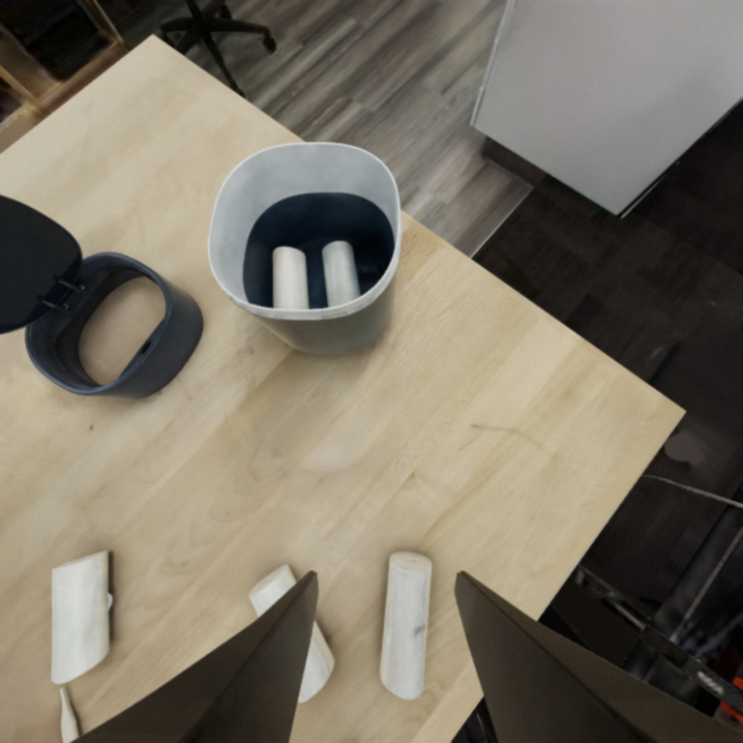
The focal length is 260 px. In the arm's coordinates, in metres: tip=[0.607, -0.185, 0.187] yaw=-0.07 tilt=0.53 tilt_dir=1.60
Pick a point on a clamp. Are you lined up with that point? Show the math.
Clamp: pixel (710, 678)
Spot straight below the gripper: (386, 485)
Offset right in the picture: about 0.230 m
Offset up in the picture: about -0.121 m
Picture right, in the arm's axes = (cos(yaw), sin(yaw)) = (cos(-0.07), sin(-0.07)) = (0.998, -0.070)
Picture up, in the arm's axes = (-sin(yaw), cos(yaw)) = (0.070, 0.998)
Move = offset right * picture right + offset up * picture up = 0.230 * (0.998, -0.070) + (-0.121) * (0.070, 0.998) = (0.221, -0.137) m
New position = tip + move = (0.607, -0.185) + (0.221, -0.137) = (0.828, -0.322) m
Length of the move = sqrt(0.221^2 + (-0.137)^2) = 0.260 m
Lined up (within 0.02 m)? 0.260 >= 0.02, so no
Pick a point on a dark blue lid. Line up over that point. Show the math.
Dark blue lid: pixel (60, 309)
Spot straight below the gripper: (386, 485)
Offset right in the picture: about -0.310 m
Offset up in the picture: about 0.161 m
Picture right, in the arm's axes = (cos(yaw), sin(yaw)) = (cos(-0.07), sin(-0.07)) = (0.998, -0.070)
Picture up, in the arm's axes = (-sin(yaw), cos(yaw)) = (0.070, 0.998)
Move = offset right * picture right + offset up * picture up = -0.310 * (0.998, -0.070) + 0.161 * (0.070, 0.998) = (-0.298, 0.182) m
New position = tip + move = (0.607, -0.185) + (-0.298, 0.182) = (0.309, -0.003) m
Length of the move = sqrt((-0.298)^2 + 0.182^2) = 0.349 m
Already lined up (within 0.02 m)? 0.349 >= 0.02, so no
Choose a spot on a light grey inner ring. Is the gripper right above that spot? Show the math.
Light grey inner ring: pixel (315, 168)
Spot straight below the gripper: (386, 485)
Offset right in the picture: about -0.054 m
Offset up in the picture: about 0.253 m
Picture right, in the arm's axes = (cos(yaw), sin(yaw)) = (cos(-0.07), sin(-0.07)) = (0.998, -0.070)
Picture up, in the arm's axes = (-sin(yaw), cos(yaw)) = (0.070, 0.998)
Move = offset right * picture right + offset up * picture up = -0.054 * (0.998, -0.070) + 0.253 * (0.070, 0.998) = (-0.036, 0.256) m
New position = tip + move = (0.607, -0.185) + (-0.036, 0.256) = (0.571, 0.071) m
Length of the move = sqrt((-0.036)^2 + 0.256^2) = 0.259 m
Lined up (within 0.02 m)? 0.259 >= 0.02, so no
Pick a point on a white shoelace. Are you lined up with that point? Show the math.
White shoelace: pixel (71, 732)
Spot straight below the gripper: (386, 485)
Offset right in the picture: about -0.255 m
Offset up in the picture: about -0.191 m
Picture right, in the arm's axes = (cos(yaw), sin(yaw)) = (cos(-0.07), sin(-0.07)) = (0.998, -0.070)
Picture up, in the arm's axes = (-sin(yaw), cos(yaw)) = (0.070, 0.998)
Move = offset right * picture right + offset up * picture up = -0.255 * (0.998, -0.070) + (-0.191) * (0.070, 0.998) = (-0.268, -0.173) m
New position = tip + move = (0.607, -0.185) + (-0.268, -0.173) = (0.339, -0.358) m
Length of the move = sqrt((-0.268)^2 + (-0.173)^2) = 0.319 m
Lined up (within 0.02 m)? 0.319 >= 0.02, so no
